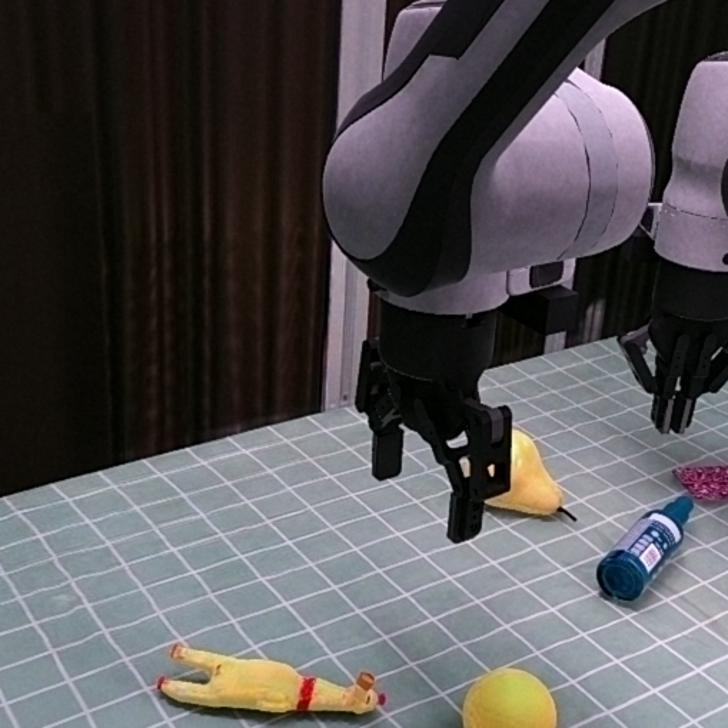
- relative depth the spot at pixel <369, 312> wrt the blue bottle near <634, 548>: 412 millimeters
- the yellow ball near <512, 700> depth estimate: 733 millimeters
- sensor-to-flat rectangle near <724, 476> distance: 1129 millimeters
- the spot at pixel <216, 575> vs the yellow rubber chicken near <275, 682> farther: The spot at pixel <216, 575>
- camera-to-spot at pixel <478, 630> distance: 894 millimeters
- the spot at pixel <268, 445>-the spot at pixel <67, 635> closer to camera: The spot at pixel <67, 635>
- distance from camera to the spot at pixel <301, 170>: 1221 millimeters
- spatial distance the spot at pixel <268, 445> to the yellow ball near <512, 700>: 480 millimeters
